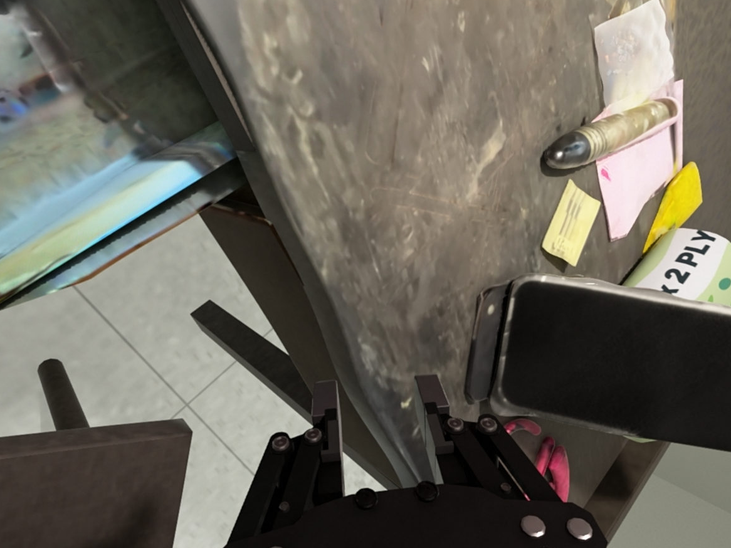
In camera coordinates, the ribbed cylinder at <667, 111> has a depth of 33.5 centimeters.
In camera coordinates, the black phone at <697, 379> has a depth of 26.6 centimeters.
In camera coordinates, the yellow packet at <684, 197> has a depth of 40.3 centimeters.
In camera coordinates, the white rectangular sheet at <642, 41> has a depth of 30.4 centimeters.
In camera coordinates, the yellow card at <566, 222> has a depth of 30.4 centimeters.
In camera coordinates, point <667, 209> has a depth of 39.8 centimeters.
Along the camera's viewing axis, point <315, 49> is 17.6 centimeters out.
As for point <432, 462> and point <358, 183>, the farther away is point <358, 183>.
